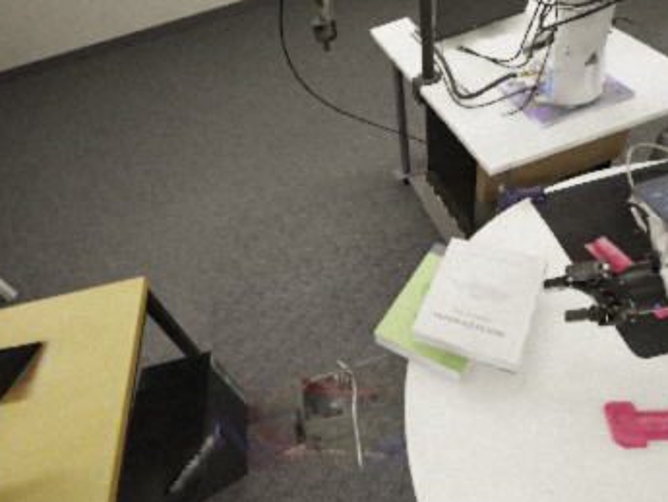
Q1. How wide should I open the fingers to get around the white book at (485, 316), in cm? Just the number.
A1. 18.2

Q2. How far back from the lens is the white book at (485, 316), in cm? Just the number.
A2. 82.4

